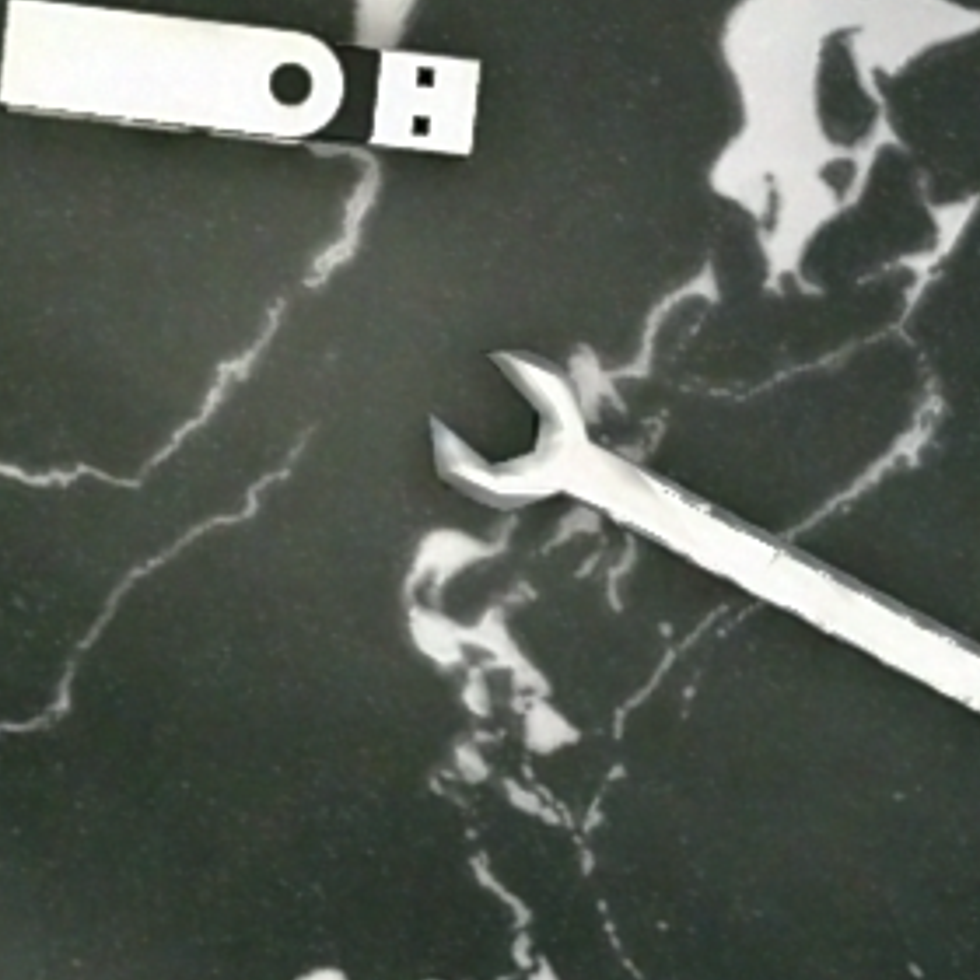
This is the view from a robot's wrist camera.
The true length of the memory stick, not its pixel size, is 0.06 m.
